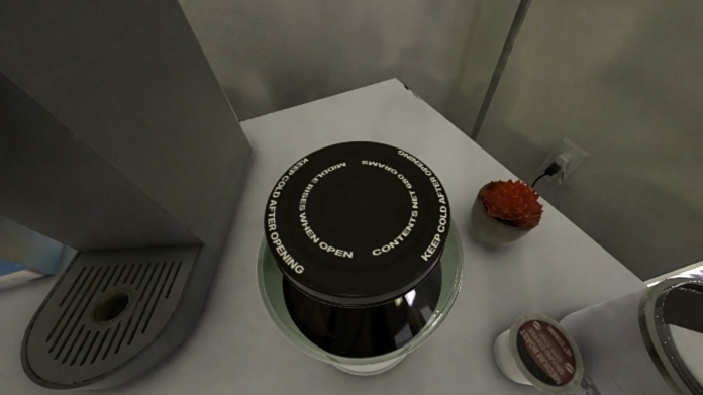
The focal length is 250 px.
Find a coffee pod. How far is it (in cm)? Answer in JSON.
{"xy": [545, 343], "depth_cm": 17.9}
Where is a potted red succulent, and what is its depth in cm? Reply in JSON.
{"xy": [498, 200], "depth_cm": 23.1}
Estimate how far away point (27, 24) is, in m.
0.113
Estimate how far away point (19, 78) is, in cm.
10.9
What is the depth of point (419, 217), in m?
0.084
